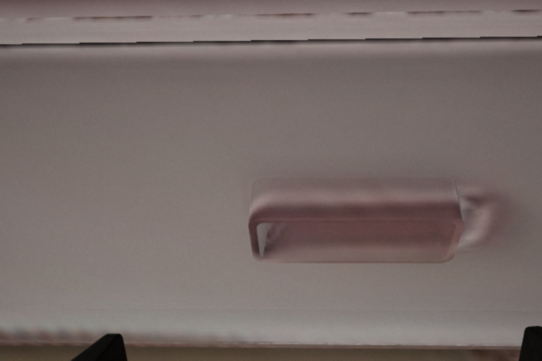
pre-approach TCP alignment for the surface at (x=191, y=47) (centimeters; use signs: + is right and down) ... -2.4, -5.4
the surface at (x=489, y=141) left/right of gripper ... right
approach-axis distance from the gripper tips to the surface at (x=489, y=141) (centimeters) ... 2.7
